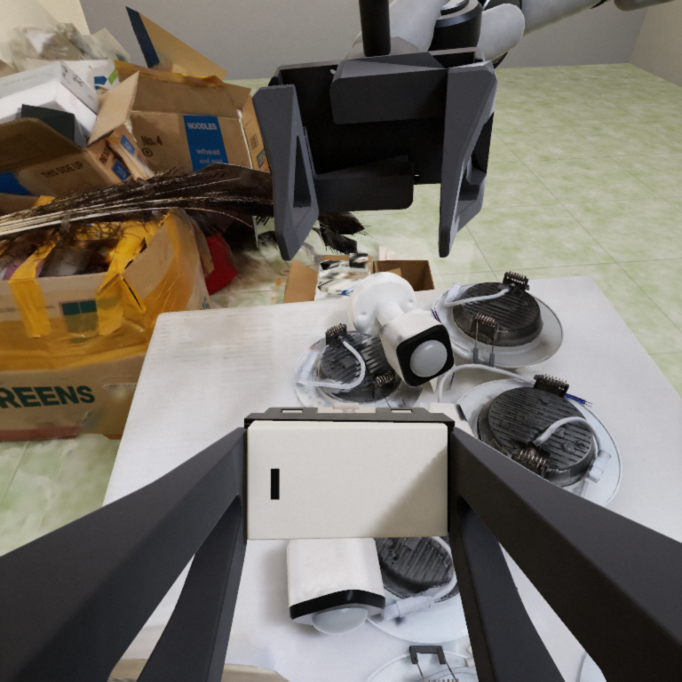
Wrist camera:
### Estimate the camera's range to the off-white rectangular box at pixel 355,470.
90 millimeters

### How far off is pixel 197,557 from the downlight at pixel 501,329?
352 millimeters

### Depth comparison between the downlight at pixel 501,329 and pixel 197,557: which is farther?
The downlight at pixel 501,329

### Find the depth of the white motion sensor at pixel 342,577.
246 millimeters

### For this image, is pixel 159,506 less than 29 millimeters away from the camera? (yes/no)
No

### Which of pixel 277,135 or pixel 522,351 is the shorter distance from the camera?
Pixel 277,135

